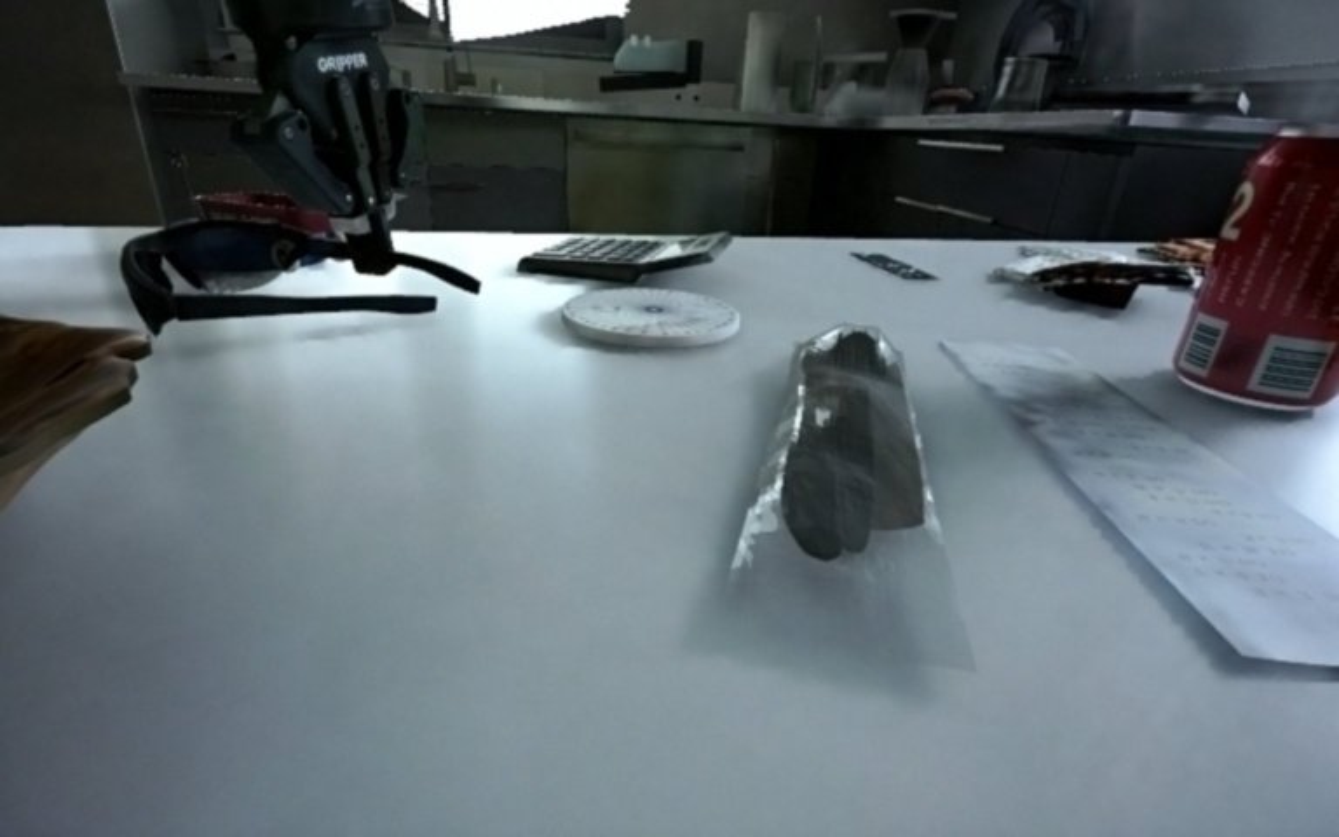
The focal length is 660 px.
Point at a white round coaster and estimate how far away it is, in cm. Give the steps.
Pixel: (626, 314)
Edges: (561, 318), (738, 318)
Size in pixels = 738 − 561 = 177 px
Real size ≈ 10.0 cm
Distance from the camera = focal length × real size / size in pixels = 660 × 10.0 / 177 = 37.3 cm
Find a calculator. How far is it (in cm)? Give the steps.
Pixel: (616, 264)
Edges: (517, 263), (717, 256)
Size in pixels = √((717 − 517)² + (263 − 256)²) = 200 px
Real size ≈ 14.7 cm
Distance from the camera = focal length × real size / size in pixels = 660 × 14.7 / 200 = 48.5 cm
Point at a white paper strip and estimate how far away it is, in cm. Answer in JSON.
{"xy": [1231, 541], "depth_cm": 20.2}
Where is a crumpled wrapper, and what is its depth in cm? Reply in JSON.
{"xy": [1085, 279], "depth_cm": 48.6}
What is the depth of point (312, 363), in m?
0.301
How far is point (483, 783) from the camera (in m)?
0.118
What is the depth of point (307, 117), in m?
0.326
